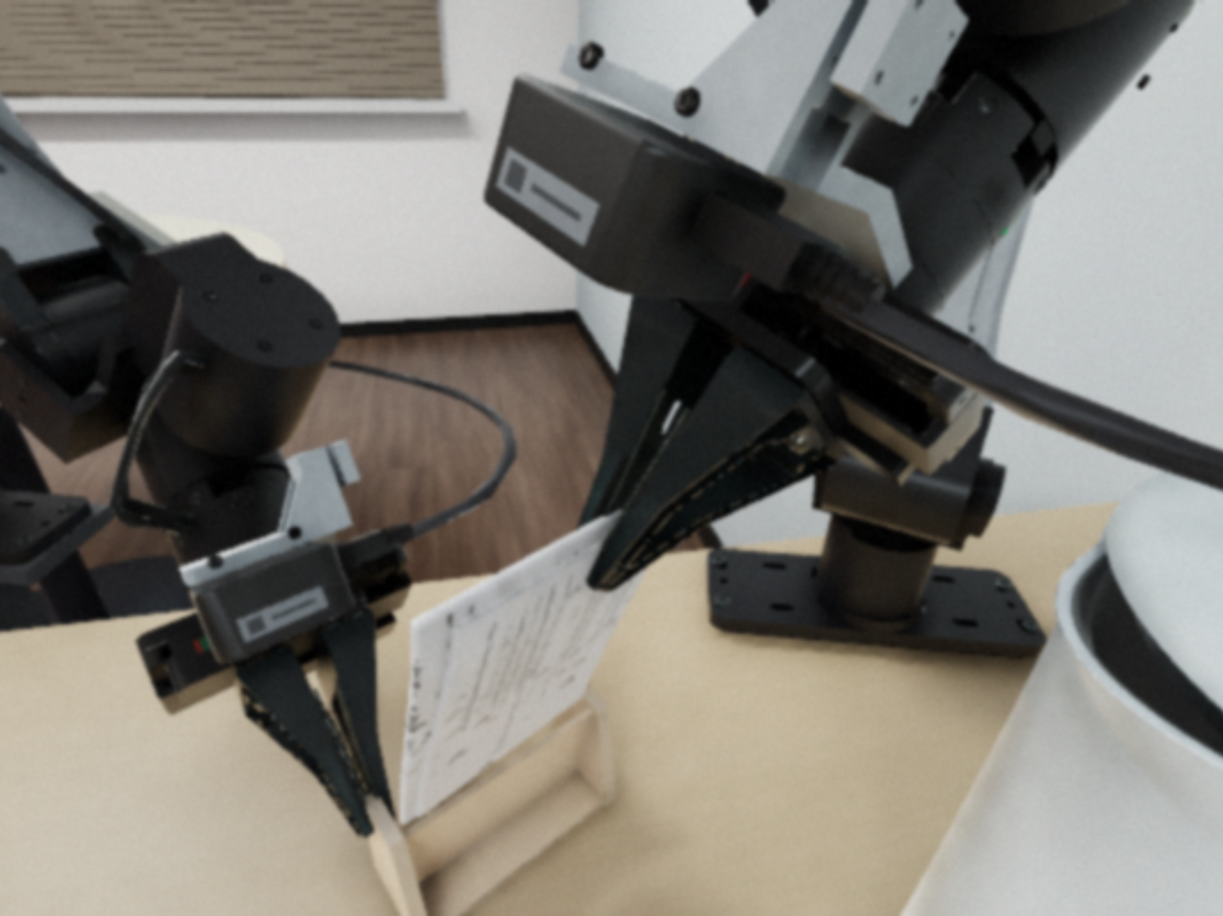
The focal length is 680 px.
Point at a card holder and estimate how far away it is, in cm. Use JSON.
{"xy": [462, 827], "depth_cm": 28.6}
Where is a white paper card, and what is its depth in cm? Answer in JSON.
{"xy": [466, 708], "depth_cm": 20.1}
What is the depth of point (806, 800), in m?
0.33
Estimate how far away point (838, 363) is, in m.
0.19
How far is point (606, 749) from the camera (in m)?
0.31
